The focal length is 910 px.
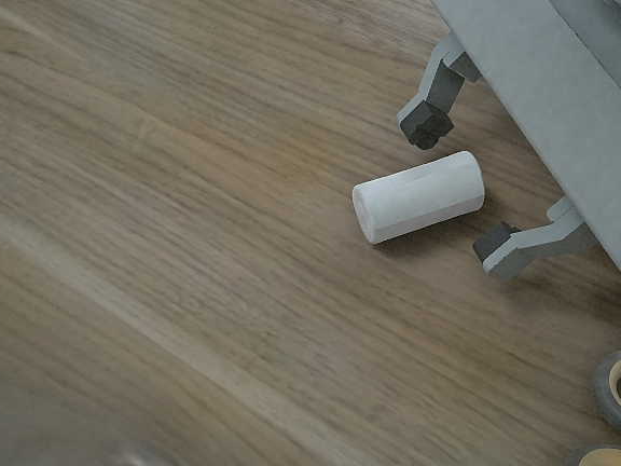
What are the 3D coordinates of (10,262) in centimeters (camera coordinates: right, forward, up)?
(-14.0, 42.9, -1.4)

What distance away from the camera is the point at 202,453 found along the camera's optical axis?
1.191 ft

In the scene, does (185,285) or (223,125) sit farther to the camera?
(223,125)

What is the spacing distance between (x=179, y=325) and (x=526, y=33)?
0.191 metres

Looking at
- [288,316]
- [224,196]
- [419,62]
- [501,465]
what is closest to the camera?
[501,465]

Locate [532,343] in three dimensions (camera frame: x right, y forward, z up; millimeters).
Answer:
(92, 373, -46)

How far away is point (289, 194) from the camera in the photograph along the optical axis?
1.417ft

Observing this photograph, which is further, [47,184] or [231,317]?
[47,184]

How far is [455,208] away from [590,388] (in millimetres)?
94

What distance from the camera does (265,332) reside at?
0.391 m

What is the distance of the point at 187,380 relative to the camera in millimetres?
382

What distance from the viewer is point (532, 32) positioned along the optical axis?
0.358 metres

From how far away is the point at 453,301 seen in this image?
1.275 feet

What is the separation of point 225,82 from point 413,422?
8.40 inches

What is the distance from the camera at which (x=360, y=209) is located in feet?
1.300

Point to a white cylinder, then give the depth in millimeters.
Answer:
(417, 194), 384 millimeters

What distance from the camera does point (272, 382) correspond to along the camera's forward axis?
37.7 centimetres
